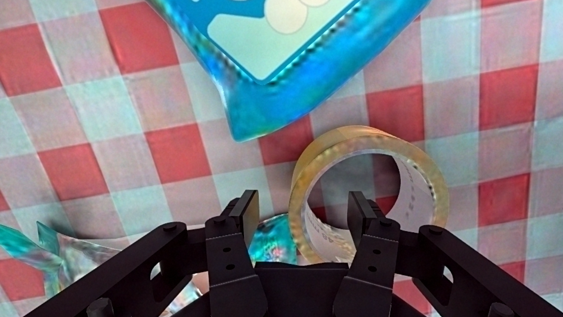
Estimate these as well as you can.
Prompt: Sideways move to line up with pixel <206, 174>, please. Report lengths in inches. Reply in plain English.
Response: Compared with the fingertips, pixel <206, 174> sits off to the side by 2.9 inches left.

Prompt: Measure the sideways offset of pixel <116, 137> from the jaws. Report lengths in inches. Reply in plain English.
Response: The horizontal offset in the image from the tool tip to pixel <116, 137> is 5.4 inches left.

Prompt: How do I reposition the tool tip sideways and up or down so it's aimed at pixel <135, 92> (inches)? Reply in plain English.
Response: To line the gripper up with pixel <135, 92>, it should move 4.6 inches left and 2.6 inches up.

Prompt: Tell me the distance from the viewpoint to pixel <116, 137>. Report lengths in inches. Reply in plain English.
Response: From the viewpoint of this photo, pixel <116, 137> is 7.4 inches away.

Prompt: In gripper-forward terms, how far away is pixel <206, 174> from the tips (inches)? Reply in plain English.
Response: Along where the gripper points, the separation between its tips and pixel <206, 174> is 1.9 inches.

